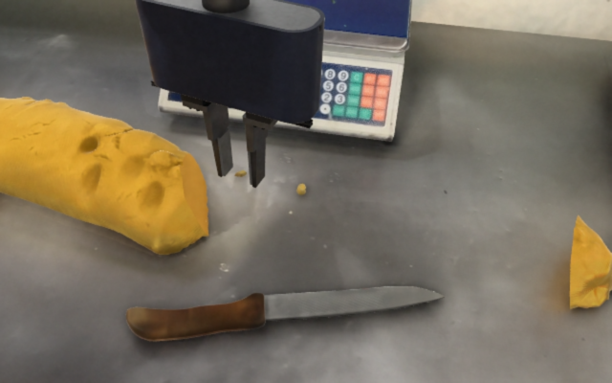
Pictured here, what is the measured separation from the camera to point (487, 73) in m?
0.850

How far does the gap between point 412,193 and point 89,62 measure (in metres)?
0.538

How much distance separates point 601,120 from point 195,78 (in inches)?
23.67

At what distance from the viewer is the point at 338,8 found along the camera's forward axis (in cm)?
75.0

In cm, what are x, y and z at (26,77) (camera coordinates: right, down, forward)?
(-41.7, -17.0, 81.6)

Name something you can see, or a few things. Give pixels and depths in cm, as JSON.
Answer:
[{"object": "knife", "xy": [207, 319], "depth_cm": 51.9}, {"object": "long yellow dough roll", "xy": [48, 161], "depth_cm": 60.9}]

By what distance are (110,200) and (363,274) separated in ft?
0.927

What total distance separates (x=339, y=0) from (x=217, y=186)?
319 millimetres

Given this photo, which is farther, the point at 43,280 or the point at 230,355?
the point at 43,280

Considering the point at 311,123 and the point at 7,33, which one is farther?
the point at 7,33

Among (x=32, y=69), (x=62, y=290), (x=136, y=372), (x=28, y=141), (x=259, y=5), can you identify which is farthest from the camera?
(x=32, y=69)

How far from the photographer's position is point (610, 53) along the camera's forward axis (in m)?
0.899

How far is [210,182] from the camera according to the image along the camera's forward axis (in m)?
0.672

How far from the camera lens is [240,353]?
1.693 ft

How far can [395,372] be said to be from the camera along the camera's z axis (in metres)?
0.506

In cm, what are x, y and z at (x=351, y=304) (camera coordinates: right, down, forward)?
(4.5, 11.2, 54.5)

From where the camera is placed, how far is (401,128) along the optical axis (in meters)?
0.752

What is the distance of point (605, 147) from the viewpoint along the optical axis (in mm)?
734
